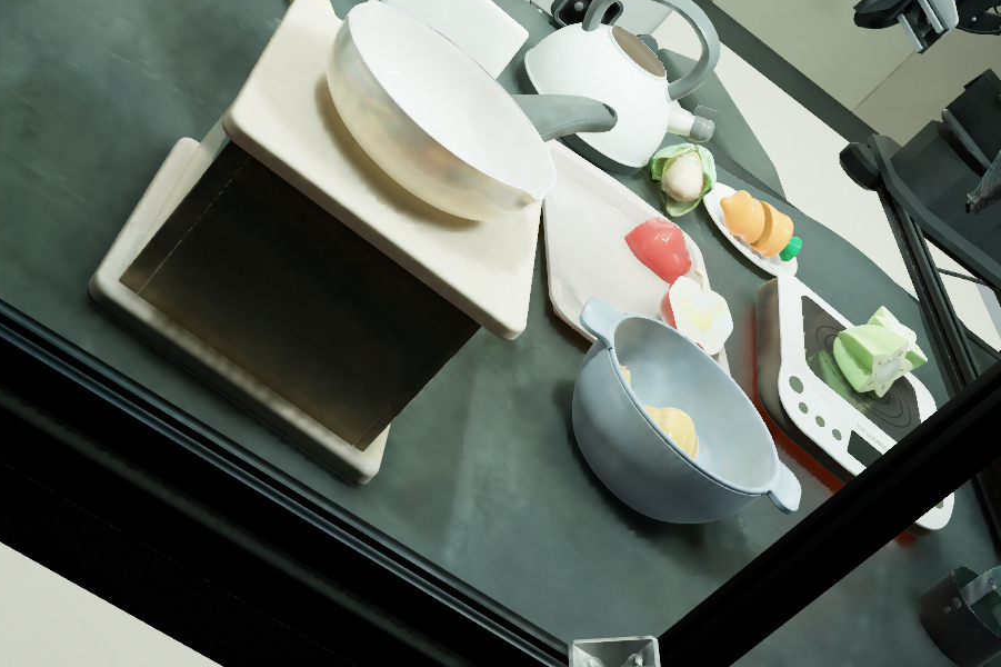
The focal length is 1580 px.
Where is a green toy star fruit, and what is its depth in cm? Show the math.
Position in the image: (861, 367)
Edge pixels: (847, 329), (894, 379)
Apparent size = √((894 − 847)² + (379 − 329)²) = 69 px
Physical size ≈ 4.6 cm
Depth = focal length × physical size / apparent size = 1580 × 4.6 / 69 = 105.3 cm
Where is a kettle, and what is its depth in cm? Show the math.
Position in the image: (587, 61)
Edge pixels: (584, 16), (680, 134)
Apparent size = √((680 − 584)² + (134 − 16)²) = 152 px
Physical size ≈ 11.3 cm
Depth = focal length × physical size / apparent size = 1580 × 11.3 / 152 = 117.5 cm
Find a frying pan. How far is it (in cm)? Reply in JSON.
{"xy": [454, 112], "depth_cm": 73.4}
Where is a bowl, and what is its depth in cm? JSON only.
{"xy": [662, 368], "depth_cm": 89.9}
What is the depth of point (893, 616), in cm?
94.7
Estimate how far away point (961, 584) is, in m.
0.992
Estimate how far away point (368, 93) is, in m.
0.634
